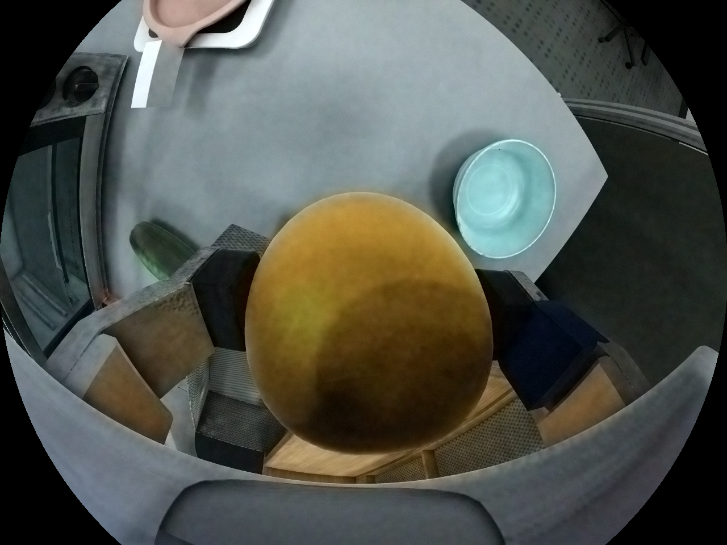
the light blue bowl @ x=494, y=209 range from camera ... 26.6 cm
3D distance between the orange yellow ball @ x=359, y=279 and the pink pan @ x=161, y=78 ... 24.1 cm
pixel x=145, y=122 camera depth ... 17.1 cm
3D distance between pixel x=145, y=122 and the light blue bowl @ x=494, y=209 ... 42.6 cm
